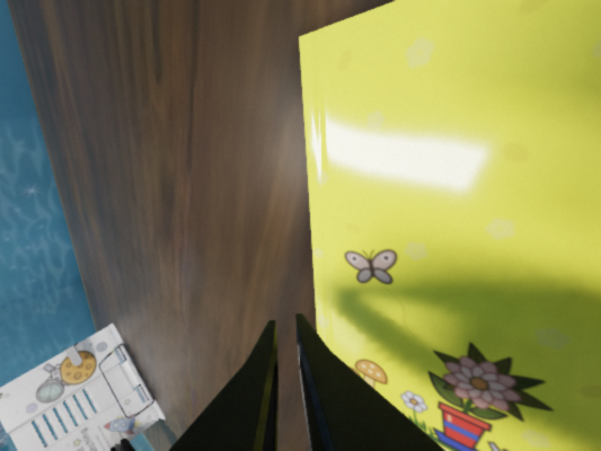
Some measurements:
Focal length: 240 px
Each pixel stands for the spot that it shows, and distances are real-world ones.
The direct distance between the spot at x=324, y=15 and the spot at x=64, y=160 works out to 16.4in.
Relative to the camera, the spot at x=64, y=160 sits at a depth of 12.8in.
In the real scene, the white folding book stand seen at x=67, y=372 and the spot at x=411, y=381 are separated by 23.9in, point to point.
